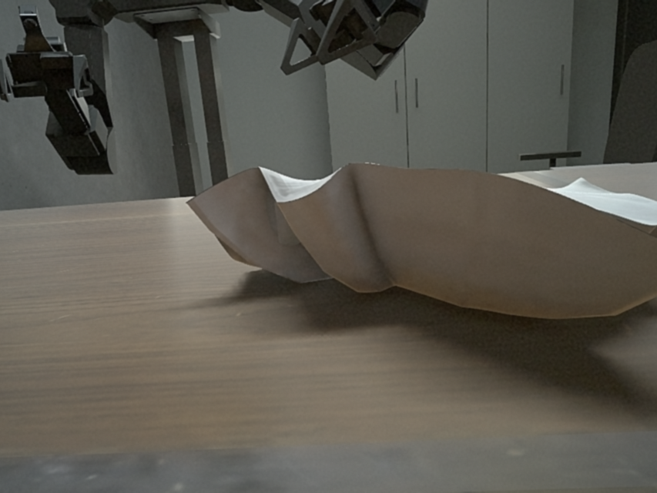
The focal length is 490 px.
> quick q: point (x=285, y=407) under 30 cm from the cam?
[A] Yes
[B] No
A
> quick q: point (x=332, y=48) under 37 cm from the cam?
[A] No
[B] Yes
A
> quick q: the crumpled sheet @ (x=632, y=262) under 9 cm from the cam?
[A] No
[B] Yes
A
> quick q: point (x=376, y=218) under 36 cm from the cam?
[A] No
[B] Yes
B
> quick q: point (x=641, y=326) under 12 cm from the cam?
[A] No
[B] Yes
A
